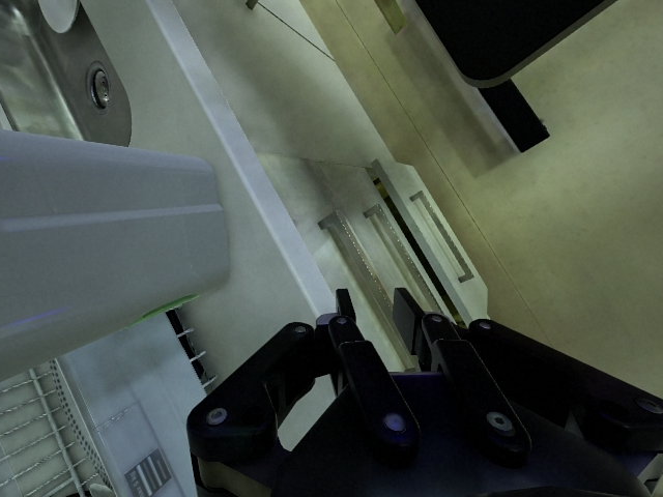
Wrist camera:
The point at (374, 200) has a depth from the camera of 23.2 inches.
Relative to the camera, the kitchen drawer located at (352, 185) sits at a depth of 21.1 inches.
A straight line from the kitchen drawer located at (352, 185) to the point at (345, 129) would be 9.0 inches long.
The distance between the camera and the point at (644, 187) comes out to 29.1 inches.
